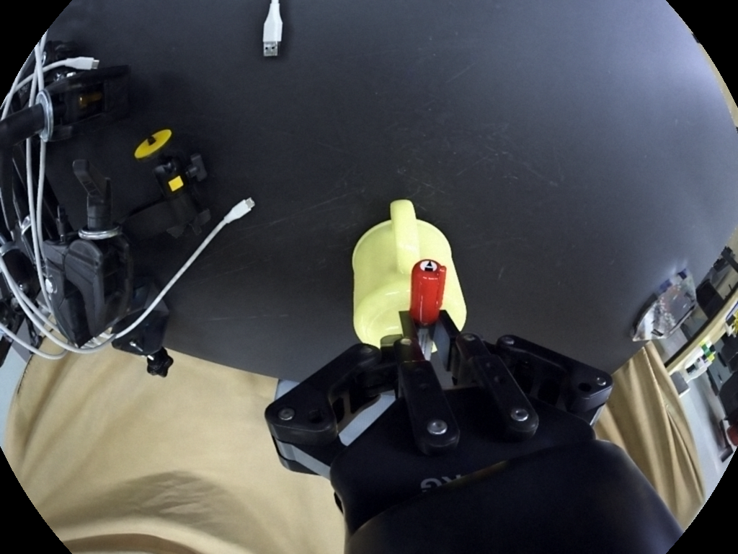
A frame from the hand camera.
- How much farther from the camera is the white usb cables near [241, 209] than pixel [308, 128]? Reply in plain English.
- About 1.5 inches.
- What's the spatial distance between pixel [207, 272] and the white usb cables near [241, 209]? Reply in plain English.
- Close to 4.0 inches.
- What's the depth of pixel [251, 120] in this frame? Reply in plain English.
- Close to 7.1 inches.
